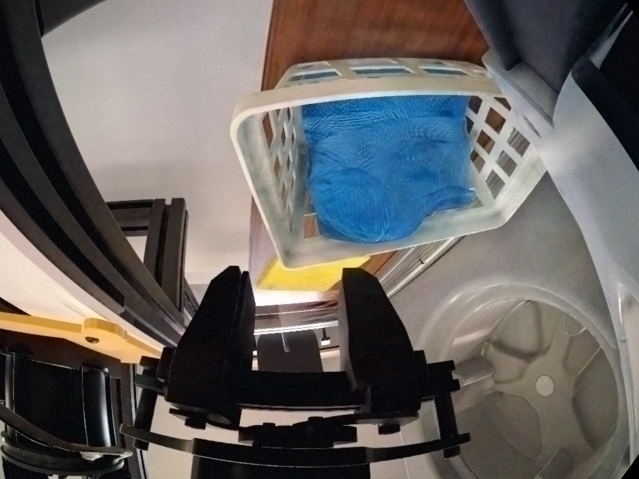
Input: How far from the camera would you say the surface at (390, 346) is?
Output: 6.7 cm.
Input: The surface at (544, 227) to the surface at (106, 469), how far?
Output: 32.8 cm.
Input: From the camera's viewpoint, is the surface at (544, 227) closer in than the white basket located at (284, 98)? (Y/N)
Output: N.
